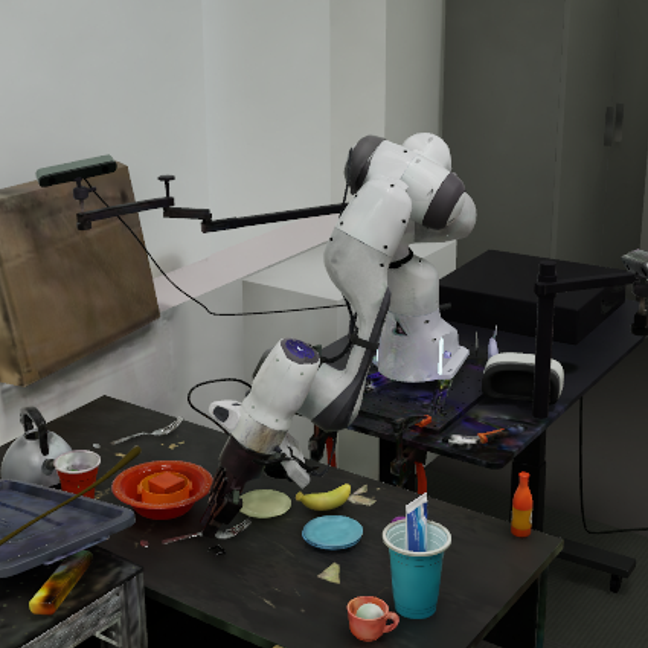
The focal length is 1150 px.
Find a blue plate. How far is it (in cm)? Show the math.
Pixel: (346, 532)
Endpoints: (303, 531), (362, 531)
Size in the image = 362 − 303 = 59 px
Real size ≈ 9.8 cm
Depth = focal length × real size / size in the image = 1150 × 9.8 / 59 = 191.0 cm
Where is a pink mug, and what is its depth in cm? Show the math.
Pixel: (365, 627)
Endpoints: (351, 600), (383, 632)
Size in the image = √((383 − 351)² + (632 − 600)²) = 45 px
Real size ≈ 6.4 cm
Depth = focal length × real size / size in the image = 1150 × 6.4 / 45 = 163.6 cm
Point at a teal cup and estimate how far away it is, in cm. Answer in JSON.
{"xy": [426, 571], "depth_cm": 166.0}
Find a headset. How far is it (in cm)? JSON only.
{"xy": [497, 384], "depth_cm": 238.6}
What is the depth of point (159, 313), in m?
2.989
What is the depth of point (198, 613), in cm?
172.8
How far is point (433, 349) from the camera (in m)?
2.345
